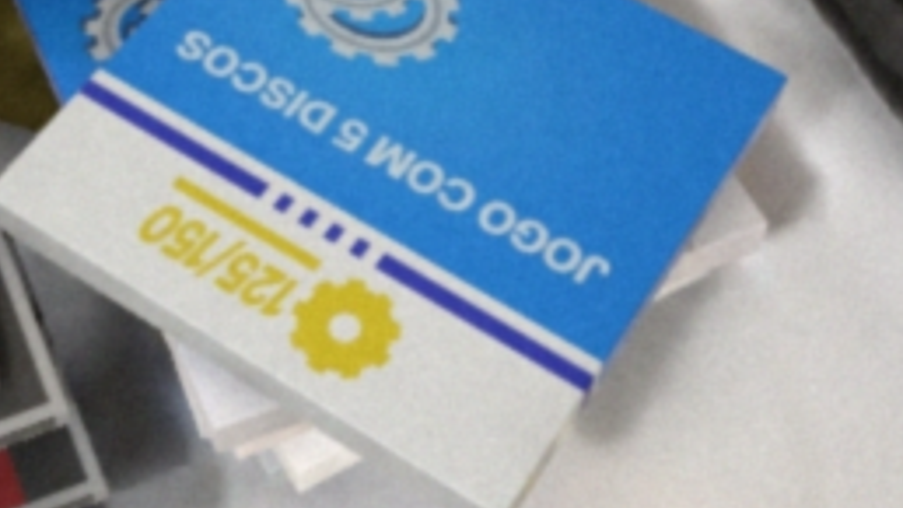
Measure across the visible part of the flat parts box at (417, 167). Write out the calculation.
True size: about 12.8 cm
Edge pixels: (160, 3), (644, 311)
Apparent size = sqrt((644 - 160)^2 + (311 - 3)^2) = 574 px
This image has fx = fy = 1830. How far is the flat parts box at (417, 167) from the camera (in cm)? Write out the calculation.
Distance from the camera = focal length * true size / apparent size = 1830 * 12.8 / 574 = 40.8 cm
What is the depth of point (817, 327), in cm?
46.6
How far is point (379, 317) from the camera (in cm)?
36.9
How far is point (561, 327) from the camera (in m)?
0.37
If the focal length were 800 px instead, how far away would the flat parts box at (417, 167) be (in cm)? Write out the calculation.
Distance from the camera = focal length * true size / apparent size = 800 * 12.8 / 574 = 17.8 cm
